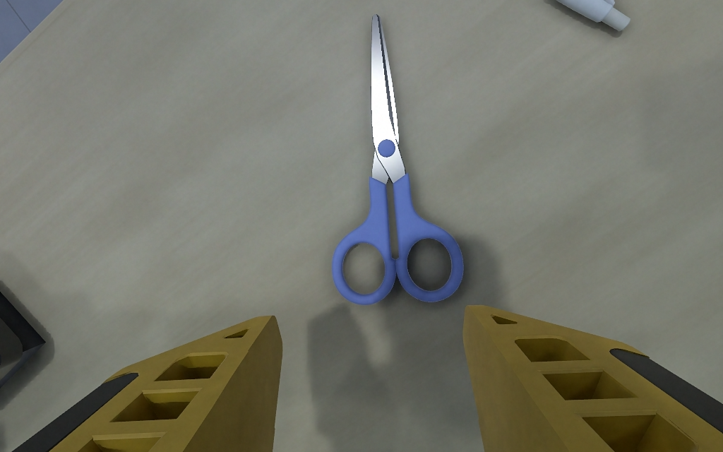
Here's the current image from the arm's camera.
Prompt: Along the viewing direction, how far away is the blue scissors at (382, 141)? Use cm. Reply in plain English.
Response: From where the picture was taken, the blue scissors at (382, 141) is about 16.1 centimetres away.

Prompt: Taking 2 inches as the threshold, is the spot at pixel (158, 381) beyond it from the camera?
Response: Yes.

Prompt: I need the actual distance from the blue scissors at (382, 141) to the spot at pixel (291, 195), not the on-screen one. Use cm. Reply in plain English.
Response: The blue scissors at (382, 141) and the spot at pixel (291, 195) sit about 5.4 centimetres from each other.

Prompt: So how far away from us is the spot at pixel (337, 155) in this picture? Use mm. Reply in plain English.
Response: The estimated depth of the spot at pixel (337, 155) from the camera is 170 millimetres.

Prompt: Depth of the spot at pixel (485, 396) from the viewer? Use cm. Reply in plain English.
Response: The camera is separated from the spot at pixel (485, 396) by 7.8 centimetres.

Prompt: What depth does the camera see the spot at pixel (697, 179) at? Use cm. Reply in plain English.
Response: The camera is separated from the spot at pixel (697, 179) by 15.5 centimetres.

